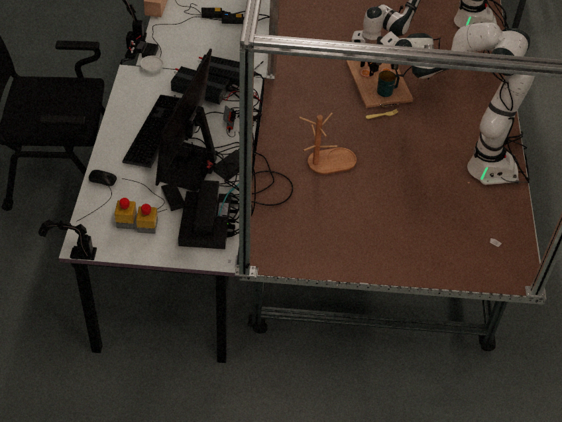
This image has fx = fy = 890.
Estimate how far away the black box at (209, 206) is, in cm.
365.0
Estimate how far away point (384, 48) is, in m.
2.65
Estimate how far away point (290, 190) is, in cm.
376.8
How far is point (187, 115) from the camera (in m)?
3.60
